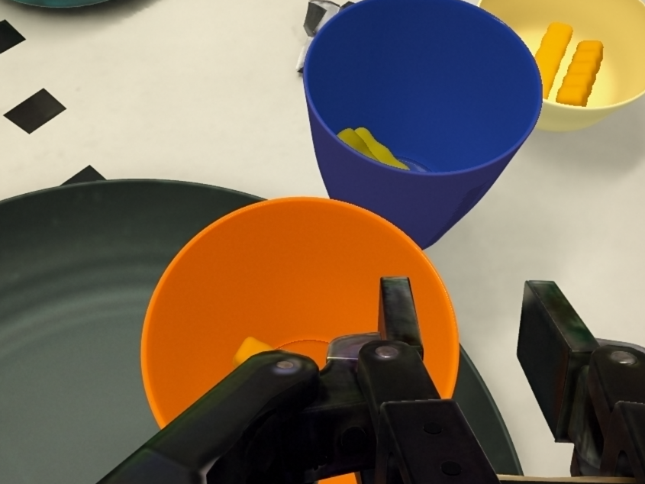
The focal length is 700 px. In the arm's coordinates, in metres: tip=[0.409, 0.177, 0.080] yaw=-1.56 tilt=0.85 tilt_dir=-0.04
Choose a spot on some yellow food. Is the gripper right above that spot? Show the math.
Yellow food: pixel (585, 75)
Spot straight below the gripper: (415, 401)
Gap right in the image ~ 0.077 m
Gap up in the image ~ 0.141 m
Image right, in the arm's axes = (cos(yaw), sin(yaw)) = (cos(-1.56), sin(-1.56)) = (0.011, -1.000)
Image up, in the arm's axes = (-sin(yaw), cos(yaw)) = (1.000, 0.011)
Move = gap right * image right + gap up * image up = 0.077 * (0.011, -1.000) + 0.141 * (1.000, 0.011) = (0.142, -0.075) m
New position = tip + move = (0.409, 0.177) + (0.142, -0.075) = (0.551, 0.102) m
Distance to move = sqrt(0.142**2 + (-0.075)**2) = 0.161 m
Lined up (within 0.02 m)? 0.161 >= 0.02, so no
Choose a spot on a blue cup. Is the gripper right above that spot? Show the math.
Blue cup: pixel (435, 75)
Spot straight below the gripper: (415, 401)
Gap right in the image ~ 0.007 m
Gap up in the image ~ 0.120 m
Image right, in the arm's axes = (cos(yaw), sin(yaw)) = (cos(-1.56), sin(-1.56)) = (0.011, -1.000)
Image up, in the arm's axes = (-sin(yaw), cos(yaw)) = (1.000, 0.011)
Move = gap right * image right + gap up * image up = 0.007 * (0.011, -1.000) + 0.120 * (1.000, 0.011) = (0.120, -0.006) m
New position = tip + move = (0.409, 0.177) + (0.120, -0.006) = (0.529, 0.171) m
Distance to move = sqrt(0.120**2 + (-0.006)**2) = 0.120 m
Lined up (within 0.02 m)? 0.120 >= 0.02, so no
